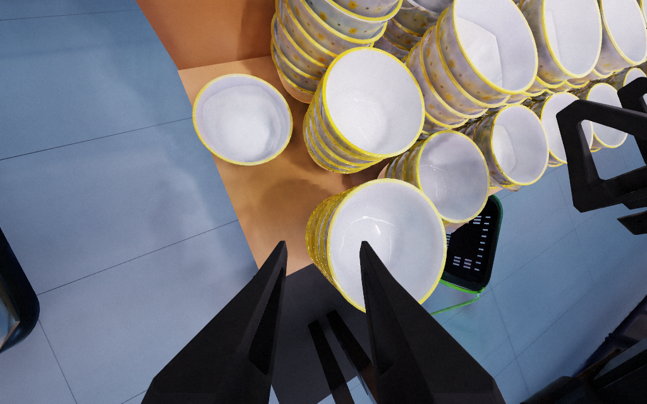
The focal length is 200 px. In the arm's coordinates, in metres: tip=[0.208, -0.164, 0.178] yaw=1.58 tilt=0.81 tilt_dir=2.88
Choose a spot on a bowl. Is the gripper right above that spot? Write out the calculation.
Bowl: at (355, 88)
Spot straight below the gripper: (290, 227)
Error right in the image: about 0.070 m
Error up in the image: about 0.181 m
Image right, in the arm's axes = (cos(yaw), sin(yaw)) = (cos(1.58), sin(1.58)) = (-0.009, 1.000)
Image up, in the arm's axes = (-sin(yaw), cos(yaw)) = (-1.000, -0.009)
Move = error right * image right + error up * image up = 0.070 * (-0.009, 1.000) + 0.181 * (-1.000, -0.009) = (-0.182, 0.068) m
Goal = tip + move = (0.208, -0.164) + (-0.182, 0.068) = (0.026, -0.096) m
Length of the move = sqrt((-0.182)^2 + 0.068^2) = 0.194 m
Lined up (within 0.02 m)? 0.194 >= 0.02, so no
